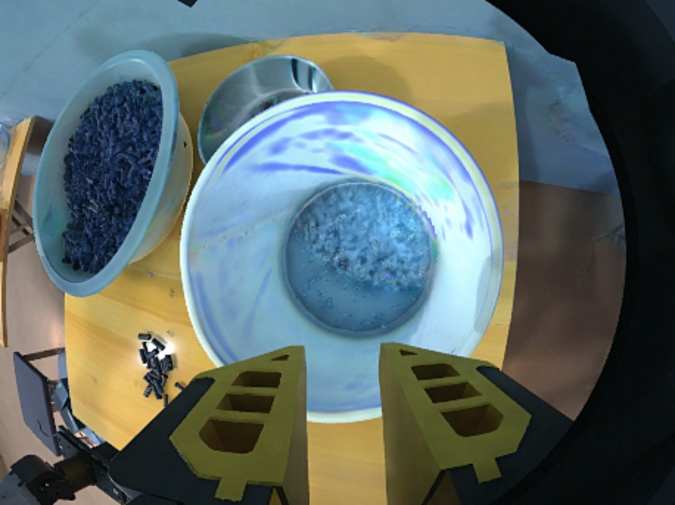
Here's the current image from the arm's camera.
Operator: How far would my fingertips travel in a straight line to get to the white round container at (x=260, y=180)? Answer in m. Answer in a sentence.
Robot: I estimate 0.138 m.
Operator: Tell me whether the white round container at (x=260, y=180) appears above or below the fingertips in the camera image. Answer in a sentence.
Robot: The white round container at (x=260, y=180) appears above the fingertips in the camera image.
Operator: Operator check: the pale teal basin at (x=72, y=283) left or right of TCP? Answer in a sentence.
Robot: It's left for the pale teal basin at (x=72, y=283).
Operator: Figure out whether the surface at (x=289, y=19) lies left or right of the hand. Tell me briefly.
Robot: From what I can see, left.
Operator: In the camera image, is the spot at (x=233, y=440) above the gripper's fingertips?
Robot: No.
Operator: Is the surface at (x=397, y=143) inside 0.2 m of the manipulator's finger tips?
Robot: Yes.
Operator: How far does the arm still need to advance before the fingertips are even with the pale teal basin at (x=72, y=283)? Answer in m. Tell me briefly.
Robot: Around 0.142 m to go.
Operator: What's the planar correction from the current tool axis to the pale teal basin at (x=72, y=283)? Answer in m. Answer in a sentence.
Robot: You'd move 0.273 m to the left and 0.067 m down.
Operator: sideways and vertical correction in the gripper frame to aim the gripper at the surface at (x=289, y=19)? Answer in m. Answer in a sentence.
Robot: The in-plane displacement from the gripper axis to the surface at (x=289, y=19) amounts to 0.045 m to the left and 0.188 m up.
